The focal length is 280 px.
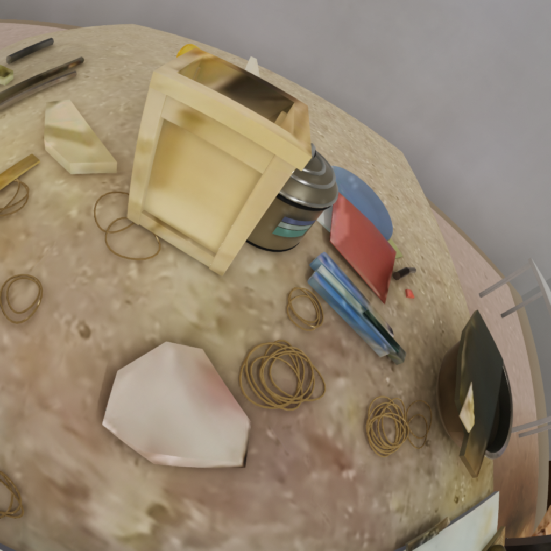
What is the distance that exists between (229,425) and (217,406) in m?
0.02

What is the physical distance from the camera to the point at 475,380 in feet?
0.88

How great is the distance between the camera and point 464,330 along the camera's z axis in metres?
0.31

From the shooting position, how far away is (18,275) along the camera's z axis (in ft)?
0.54

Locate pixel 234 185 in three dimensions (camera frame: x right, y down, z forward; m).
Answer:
(-0.029, -0.065, 0.191)

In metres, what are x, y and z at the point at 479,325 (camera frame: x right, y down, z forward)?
(0.317, 0.077, 0.342)

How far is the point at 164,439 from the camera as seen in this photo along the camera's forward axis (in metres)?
0.16

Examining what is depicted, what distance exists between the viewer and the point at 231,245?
0.23 metres

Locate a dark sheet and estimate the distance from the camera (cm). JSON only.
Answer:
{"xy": [485, 376], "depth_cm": 28.6}

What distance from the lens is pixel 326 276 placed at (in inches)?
12.21

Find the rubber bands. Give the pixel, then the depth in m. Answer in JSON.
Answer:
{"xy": [289, 402], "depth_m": 0.227}

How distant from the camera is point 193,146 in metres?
0.17

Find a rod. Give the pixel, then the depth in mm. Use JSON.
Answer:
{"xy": [57, 69], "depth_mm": 286}

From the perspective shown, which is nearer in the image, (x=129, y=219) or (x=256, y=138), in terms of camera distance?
(x=256, y=138)

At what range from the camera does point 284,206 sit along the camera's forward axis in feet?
0.84

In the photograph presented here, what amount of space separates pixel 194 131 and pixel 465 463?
15.81 inches

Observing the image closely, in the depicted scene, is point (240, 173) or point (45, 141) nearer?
point (240, 173)

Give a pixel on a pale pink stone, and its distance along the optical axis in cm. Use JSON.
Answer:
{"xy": [169, 428], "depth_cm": 16.3}

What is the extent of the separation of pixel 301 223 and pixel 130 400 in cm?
21.9

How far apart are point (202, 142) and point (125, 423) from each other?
199mm

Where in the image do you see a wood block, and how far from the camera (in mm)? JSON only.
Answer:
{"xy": [93, 158], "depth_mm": 240}

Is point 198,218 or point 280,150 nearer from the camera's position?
point 280,150

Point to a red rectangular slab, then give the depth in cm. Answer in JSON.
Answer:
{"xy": [373, 261], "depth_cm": 37.9}
